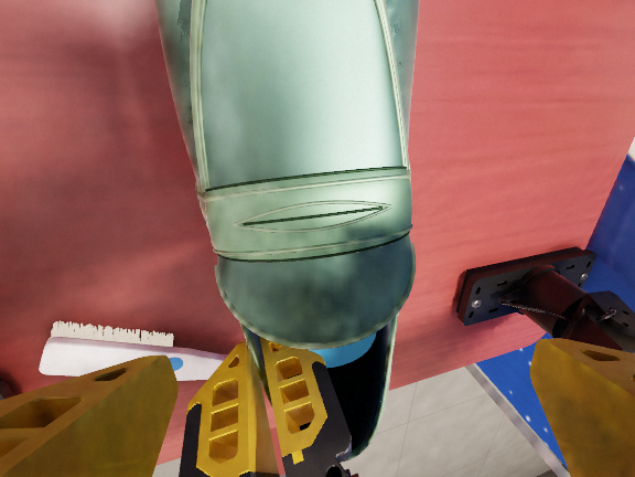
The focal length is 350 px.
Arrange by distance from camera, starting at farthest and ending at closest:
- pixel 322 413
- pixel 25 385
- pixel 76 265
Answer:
pixel 25 385 → pixel 76 265 → pixel 322 413

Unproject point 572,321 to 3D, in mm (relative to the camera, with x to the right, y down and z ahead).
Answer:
(262, 85, 345)

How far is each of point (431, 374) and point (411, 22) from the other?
467mm

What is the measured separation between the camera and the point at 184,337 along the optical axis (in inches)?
12.72

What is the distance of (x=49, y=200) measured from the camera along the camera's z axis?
23.9 centimetres

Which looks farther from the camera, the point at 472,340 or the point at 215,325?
the point at 472,340

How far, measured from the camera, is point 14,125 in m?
0.216

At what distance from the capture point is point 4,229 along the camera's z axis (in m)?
0.240

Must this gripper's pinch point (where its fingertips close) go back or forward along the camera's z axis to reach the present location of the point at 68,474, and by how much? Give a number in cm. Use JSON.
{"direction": "back", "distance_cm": 2.8}

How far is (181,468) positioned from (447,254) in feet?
1.056

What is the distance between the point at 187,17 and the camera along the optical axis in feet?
0.361

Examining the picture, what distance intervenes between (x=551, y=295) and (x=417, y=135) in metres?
0.242

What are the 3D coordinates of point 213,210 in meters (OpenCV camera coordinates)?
(-0.038, -0.010, 0.132)

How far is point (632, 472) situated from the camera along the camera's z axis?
0.191 ft

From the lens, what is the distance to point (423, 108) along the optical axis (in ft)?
0.949

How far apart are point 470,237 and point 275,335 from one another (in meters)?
0.309

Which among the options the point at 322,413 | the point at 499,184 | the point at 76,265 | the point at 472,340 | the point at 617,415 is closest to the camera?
the point at 617,415

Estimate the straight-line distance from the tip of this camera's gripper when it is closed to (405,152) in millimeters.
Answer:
78

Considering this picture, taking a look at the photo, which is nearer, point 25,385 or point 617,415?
point 617,415

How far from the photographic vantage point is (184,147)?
0.249 metres

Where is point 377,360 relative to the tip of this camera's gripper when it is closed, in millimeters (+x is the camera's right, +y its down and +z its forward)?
(30, 44, 128)

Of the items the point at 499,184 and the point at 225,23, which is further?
the point at 499,184

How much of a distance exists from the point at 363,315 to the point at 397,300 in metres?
0.015

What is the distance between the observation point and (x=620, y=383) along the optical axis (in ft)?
0.199

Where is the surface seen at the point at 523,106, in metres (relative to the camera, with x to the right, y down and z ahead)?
(0.193, -0.123, 0.319)

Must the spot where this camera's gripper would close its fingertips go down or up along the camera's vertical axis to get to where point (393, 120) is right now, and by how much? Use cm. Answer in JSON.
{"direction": "up", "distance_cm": 7.3}

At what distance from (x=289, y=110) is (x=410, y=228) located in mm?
62
